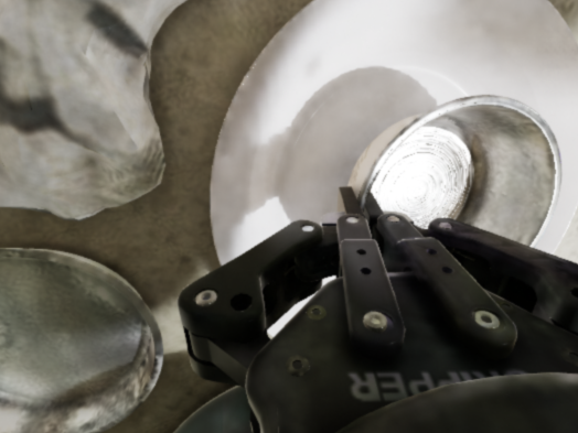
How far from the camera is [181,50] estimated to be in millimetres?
157

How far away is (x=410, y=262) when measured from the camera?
0.095 meters

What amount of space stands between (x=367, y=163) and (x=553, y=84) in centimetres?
12.4

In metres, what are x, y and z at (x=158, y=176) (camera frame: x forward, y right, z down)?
(0.145, -0.060, -0.019)

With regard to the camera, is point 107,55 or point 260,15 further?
point 260,15

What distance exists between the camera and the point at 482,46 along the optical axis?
0.166 metres

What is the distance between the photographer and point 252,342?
8.3 centimetres

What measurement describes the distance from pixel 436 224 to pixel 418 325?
0.054 metres

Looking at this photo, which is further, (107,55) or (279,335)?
(107,55)

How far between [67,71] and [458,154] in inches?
7.69

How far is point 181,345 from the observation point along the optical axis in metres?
0.220

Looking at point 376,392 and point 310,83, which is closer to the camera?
point 376,392

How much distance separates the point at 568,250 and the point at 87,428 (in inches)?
15.29

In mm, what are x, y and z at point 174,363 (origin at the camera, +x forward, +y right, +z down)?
(225, -79, 101)

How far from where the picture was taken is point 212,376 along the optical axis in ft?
0.301

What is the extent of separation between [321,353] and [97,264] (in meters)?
0.158

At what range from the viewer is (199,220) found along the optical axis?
0.191 meters

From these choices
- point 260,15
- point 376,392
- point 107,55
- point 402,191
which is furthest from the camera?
point 402,191

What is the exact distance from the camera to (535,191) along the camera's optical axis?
0.167m

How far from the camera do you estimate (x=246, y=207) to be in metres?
0.168

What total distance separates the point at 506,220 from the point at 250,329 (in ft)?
0.573

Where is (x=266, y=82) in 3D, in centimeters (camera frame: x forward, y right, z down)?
(14.0, -1.0, -6.2)

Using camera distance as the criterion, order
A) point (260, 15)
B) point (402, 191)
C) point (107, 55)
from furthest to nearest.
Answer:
point (402, 191) → point (260, 15) → point (107, 55)
